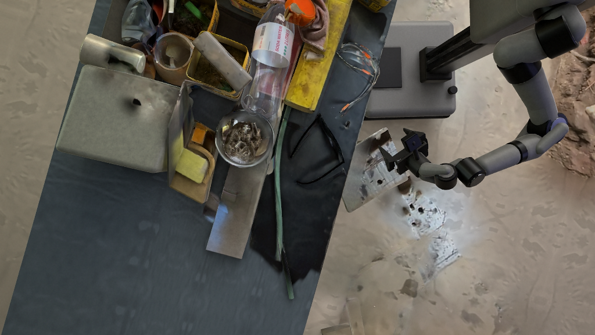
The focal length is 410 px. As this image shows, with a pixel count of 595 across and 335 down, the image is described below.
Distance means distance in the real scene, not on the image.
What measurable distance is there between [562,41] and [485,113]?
1398 millimetres

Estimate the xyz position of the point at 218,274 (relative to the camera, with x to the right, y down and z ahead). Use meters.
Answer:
(-0.242, 0.325, 1.260)

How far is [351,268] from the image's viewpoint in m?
2.22

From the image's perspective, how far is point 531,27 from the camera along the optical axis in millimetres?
1278

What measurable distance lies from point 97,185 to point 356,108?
81.4 centimetres

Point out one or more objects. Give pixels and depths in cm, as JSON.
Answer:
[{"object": "green hose", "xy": [289, 280], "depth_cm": 126.4}, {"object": "grey rectangular block", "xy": [220, 62], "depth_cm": 102.2}, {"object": "yellow-green sponge", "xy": [185, 163], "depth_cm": 114.3}, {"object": "clear plastic bottle", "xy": [269, 86], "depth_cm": 109.3}, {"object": "long yellow block", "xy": [311, 74], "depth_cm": 117.9}]

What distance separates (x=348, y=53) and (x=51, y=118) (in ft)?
5.32

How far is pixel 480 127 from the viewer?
7.482ft

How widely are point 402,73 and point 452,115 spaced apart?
0.45m

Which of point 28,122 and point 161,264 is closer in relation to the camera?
point 161,264

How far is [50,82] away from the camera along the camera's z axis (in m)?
2.09

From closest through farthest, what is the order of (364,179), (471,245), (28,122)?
(364,179)
(28,122)
(471,245)

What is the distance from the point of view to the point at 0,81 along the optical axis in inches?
81.34

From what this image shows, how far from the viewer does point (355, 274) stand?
87.56 inches

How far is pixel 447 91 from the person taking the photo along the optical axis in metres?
2.05

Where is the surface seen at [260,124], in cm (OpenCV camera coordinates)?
(-10.6, -12.2, 118.6)

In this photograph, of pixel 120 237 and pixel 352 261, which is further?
pixel 352 261

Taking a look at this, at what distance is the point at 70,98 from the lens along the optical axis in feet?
3.98
